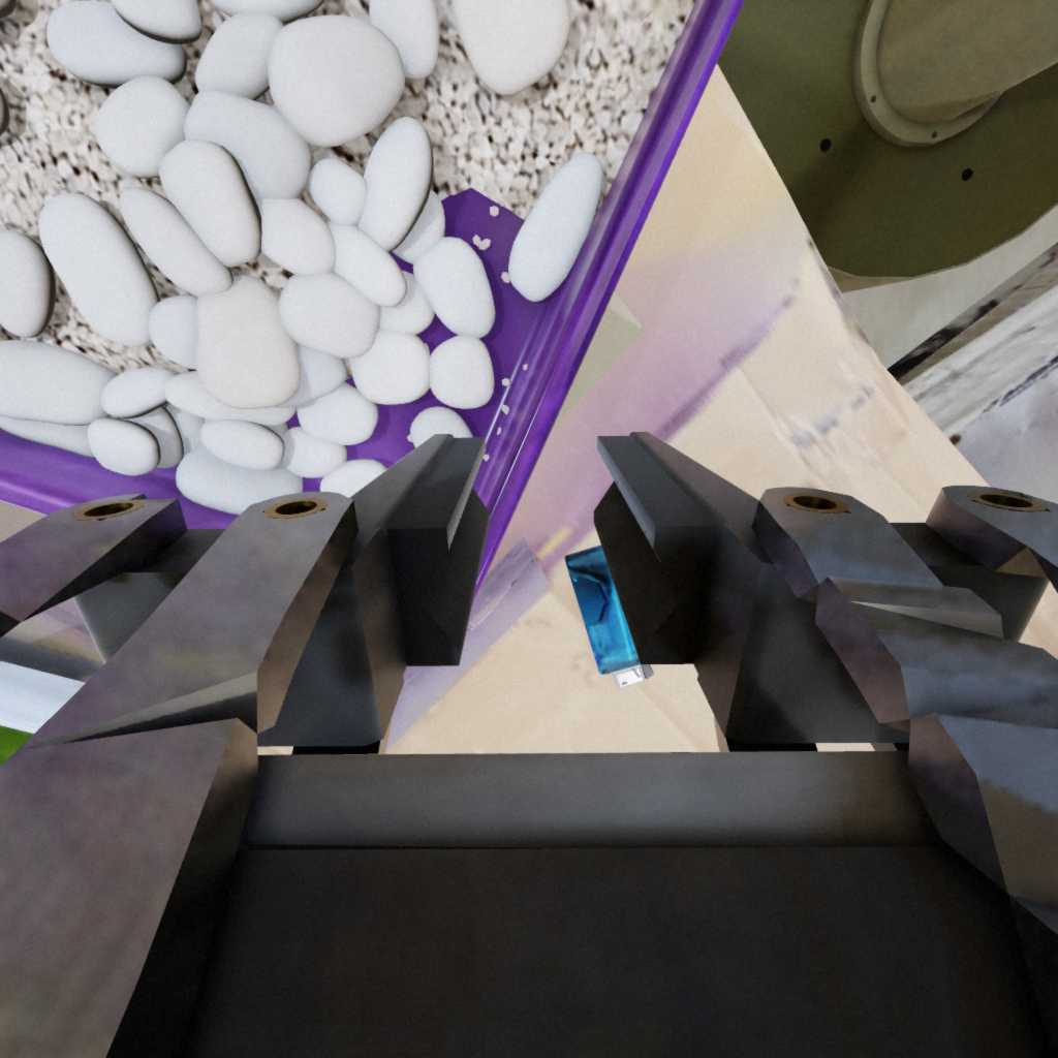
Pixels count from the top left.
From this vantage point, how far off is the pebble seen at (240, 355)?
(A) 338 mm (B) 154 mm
B
